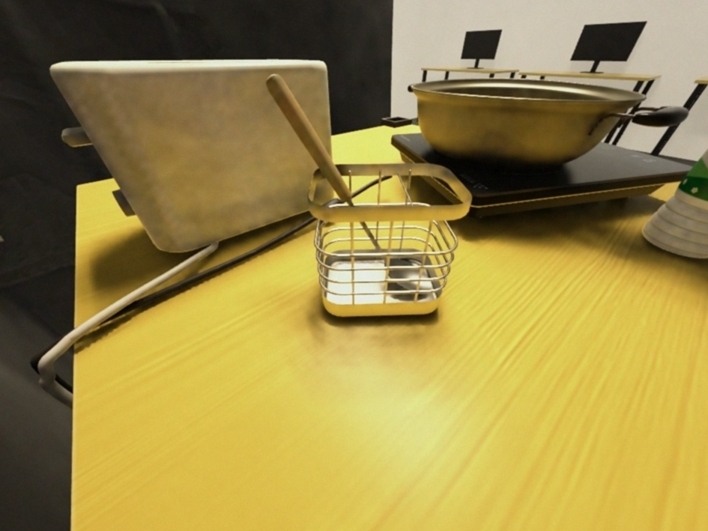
Range to the silver wire utensil holder @ <352, 282> in cm? Answer in a sentence.
The silver wire utensil holder @ <352, 282> has a depth from the camera of 17.8cm.
Tell me how far into the scene the wooden-handled utensil @ <290, 111> sits, measured from the camera. (in cm) Answer in a sentence.
The estimated depth of the wooden-handled utensil @ <290, 111> from the camera is 16.9cm.
What's the camera's distance to the black cord @ <180, 286> in cm? Answer in a sentence.
The black cord @ <180, 286> sits 22.9cm from the camera.
Could you check which is nearer to the camera, point <625, 94> or the metal pot @ <574, 109>? Answer in a sentence.
For point <625, 94> versus the metal pot @ <574, 109>, closer to the camera is the metal pot @ <574, 109>.
Not the pixel distance, the real one: how far is point <688, 285> from the silver wire utensil holder @ <352, 282> in cm? Answer in a sentence.
The segment joining point <688, 285> and the silver wire utensil holder @ <352, 282> has a length of 31.4cm.
camera to point <389, 139> distance pls
(in cm) Answer in a sentence.
Along the camera's viewing axis, point <389, 139> is 63.1cm out.
Camera distance of point <688, 285> in cm? Answer in a sentence.
As far as I can tell, point <688, 285> is 22.8cm from the camera.
